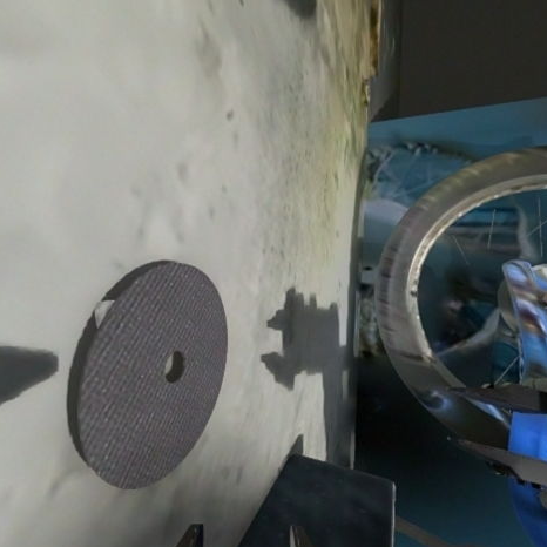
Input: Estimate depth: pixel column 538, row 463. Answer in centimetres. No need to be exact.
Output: The depth is 19 centimetres.
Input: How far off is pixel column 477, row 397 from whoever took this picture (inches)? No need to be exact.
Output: Around 8 inches.
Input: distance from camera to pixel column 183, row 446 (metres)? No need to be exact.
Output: About 0.17 metres from the camera.
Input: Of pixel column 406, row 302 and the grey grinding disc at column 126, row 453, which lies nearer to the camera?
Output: It's the grey grinding disc at column 126, row 453.
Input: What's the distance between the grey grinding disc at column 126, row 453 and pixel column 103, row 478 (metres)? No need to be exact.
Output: Approximately 0.01 metres.
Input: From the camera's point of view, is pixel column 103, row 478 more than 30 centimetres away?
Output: nope
